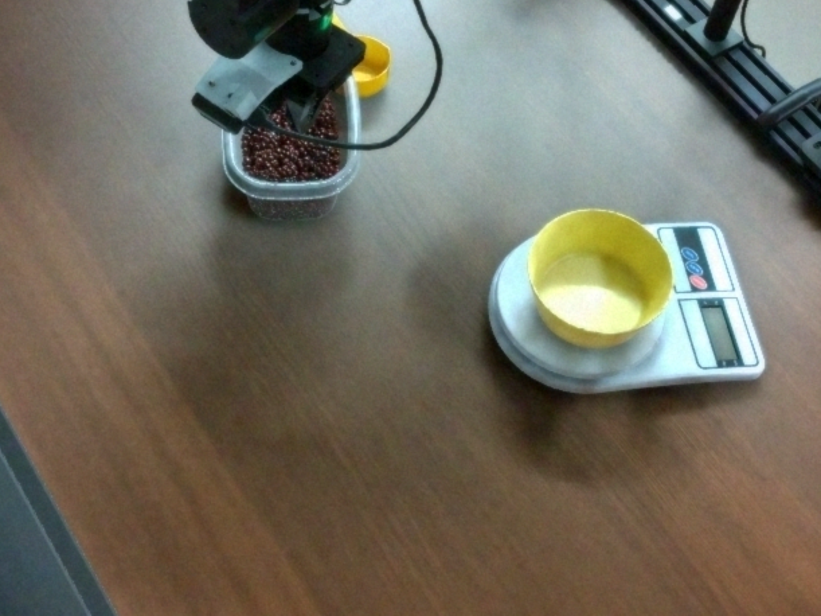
The pale yellow bowl has a width of 12 centimetres.
